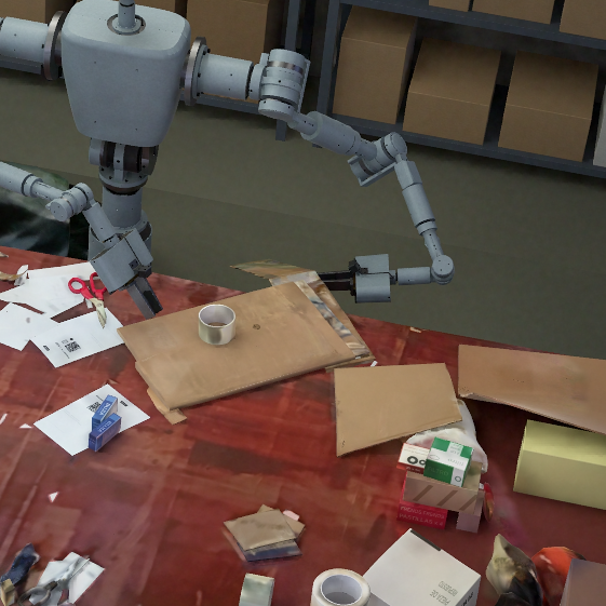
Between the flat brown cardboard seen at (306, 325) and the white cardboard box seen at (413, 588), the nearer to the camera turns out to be the white cardboard box.
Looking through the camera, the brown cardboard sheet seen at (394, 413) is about 4.36 m away.
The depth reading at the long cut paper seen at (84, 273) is 4.70 m.
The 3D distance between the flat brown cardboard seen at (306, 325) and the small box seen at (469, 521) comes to 0.70 m.
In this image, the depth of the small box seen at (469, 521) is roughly 4.12 m.
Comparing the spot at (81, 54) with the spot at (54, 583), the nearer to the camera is the spot at (54, 583).
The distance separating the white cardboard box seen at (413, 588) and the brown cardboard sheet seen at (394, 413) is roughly 0.60 m.
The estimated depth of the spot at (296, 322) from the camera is 4.59 m.
